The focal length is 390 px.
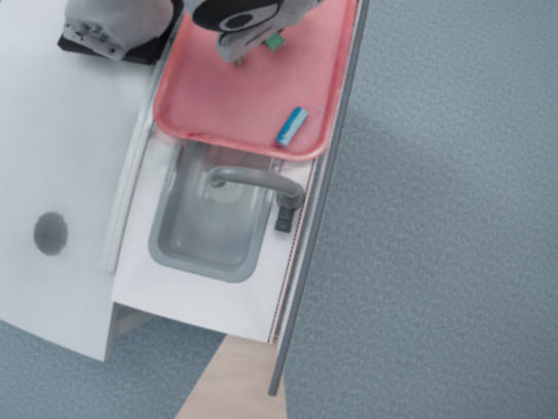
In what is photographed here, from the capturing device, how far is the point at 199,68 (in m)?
0.637

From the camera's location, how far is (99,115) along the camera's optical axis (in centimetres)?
65.1

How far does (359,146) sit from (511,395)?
1.224 meters

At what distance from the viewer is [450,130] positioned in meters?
1.403

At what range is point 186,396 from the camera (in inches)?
50.61

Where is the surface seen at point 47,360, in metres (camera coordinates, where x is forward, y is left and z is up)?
(1.287, 0.934, -0.608)

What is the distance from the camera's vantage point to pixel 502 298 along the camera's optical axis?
133.5 cm

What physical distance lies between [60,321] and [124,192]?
0.272m

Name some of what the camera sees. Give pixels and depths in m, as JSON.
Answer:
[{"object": "blue block", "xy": [289, 125], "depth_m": 0.607}]

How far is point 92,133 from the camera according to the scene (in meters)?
0.647

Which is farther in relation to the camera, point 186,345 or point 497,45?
point 497,45

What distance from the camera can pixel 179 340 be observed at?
1.309 metres

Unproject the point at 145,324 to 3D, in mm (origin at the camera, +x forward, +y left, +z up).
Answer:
(1313, 486, -419)

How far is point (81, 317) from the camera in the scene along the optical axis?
612mm

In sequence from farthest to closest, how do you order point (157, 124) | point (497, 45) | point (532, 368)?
1. point (497, 45)
2. point (532, 368)
3. point (157, 124)

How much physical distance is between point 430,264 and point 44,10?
143.1 cm

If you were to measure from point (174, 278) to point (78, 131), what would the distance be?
0.331m

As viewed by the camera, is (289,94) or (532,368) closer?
(289,94)
